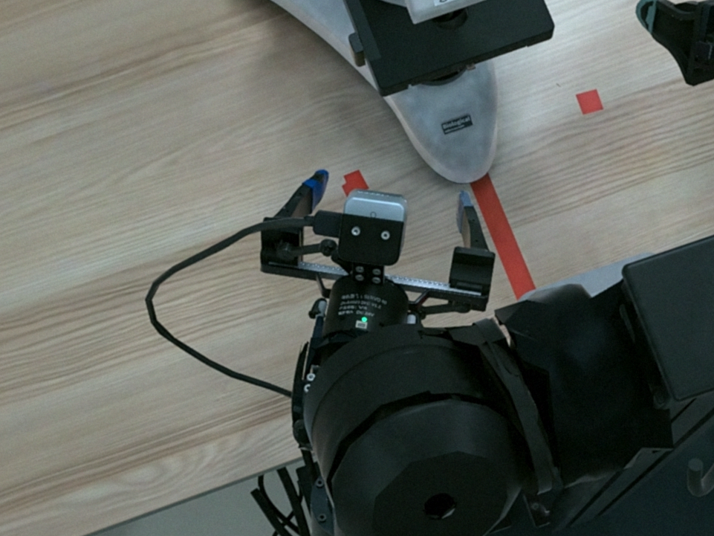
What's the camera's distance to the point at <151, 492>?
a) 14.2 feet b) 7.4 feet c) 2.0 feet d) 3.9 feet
d
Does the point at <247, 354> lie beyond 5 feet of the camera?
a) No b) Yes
a
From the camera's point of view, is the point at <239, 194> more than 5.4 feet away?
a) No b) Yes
a
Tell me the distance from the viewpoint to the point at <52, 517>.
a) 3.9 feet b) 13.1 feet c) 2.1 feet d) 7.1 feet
a
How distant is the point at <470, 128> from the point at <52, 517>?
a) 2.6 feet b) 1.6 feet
b
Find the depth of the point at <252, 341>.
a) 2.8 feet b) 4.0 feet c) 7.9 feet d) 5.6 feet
b
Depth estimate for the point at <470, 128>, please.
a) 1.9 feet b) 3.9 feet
b
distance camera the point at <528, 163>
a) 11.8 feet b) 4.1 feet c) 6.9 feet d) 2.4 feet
b
